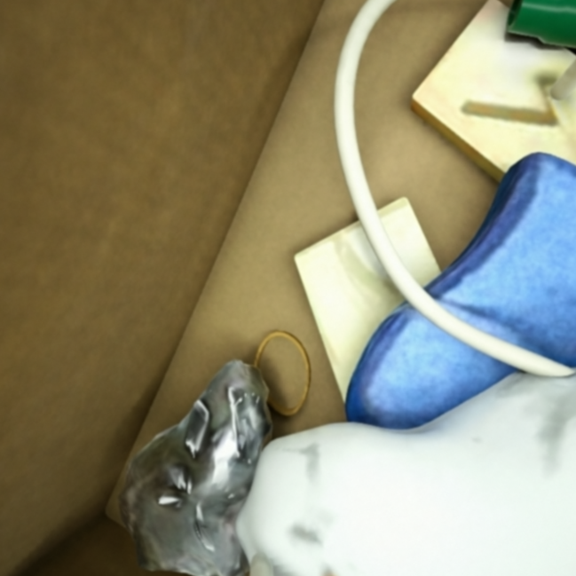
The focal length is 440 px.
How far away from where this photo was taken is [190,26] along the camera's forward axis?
0.119m

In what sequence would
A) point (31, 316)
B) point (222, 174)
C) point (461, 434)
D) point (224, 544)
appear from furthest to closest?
point (222, 174) > point (224, 544) > point (461, 434) > point (31, 316)

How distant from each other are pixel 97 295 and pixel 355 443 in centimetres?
8.8

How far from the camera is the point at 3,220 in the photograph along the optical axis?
92 mm

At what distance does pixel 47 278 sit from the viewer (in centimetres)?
11.1

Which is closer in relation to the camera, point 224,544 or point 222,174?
point 224,544

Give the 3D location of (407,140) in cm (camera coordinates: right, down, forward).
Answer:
(5.3, -6.5, 19.4)

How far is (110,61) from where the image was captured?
9.9 centimetres

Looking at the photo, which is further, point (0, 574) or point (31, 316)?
point (0, 574)

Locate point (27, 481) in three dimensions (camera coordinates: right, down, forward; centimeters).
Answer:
(-8.3, 6.2, 14.5)

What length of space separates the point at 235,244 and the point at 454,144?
10.7 centimetres

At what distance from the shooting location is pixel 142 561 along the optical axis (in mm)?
163

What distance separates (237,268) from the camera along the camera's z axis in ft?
0.685

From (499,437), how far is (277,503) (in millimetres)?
67

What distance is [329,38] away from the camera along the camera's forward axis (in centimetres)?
20.1

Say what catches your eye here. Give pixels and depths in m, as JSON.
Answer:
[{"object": "rubber band", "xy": [308, 368], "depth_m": 0.196}, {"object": "white cable", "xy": [342, 107], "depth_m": 0.137}, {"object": "foil bag", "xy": [199, 503], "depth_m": 0.152}]

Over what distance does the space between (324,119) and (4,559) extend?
209mm

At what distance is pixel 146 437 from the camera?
21.7 centimetres
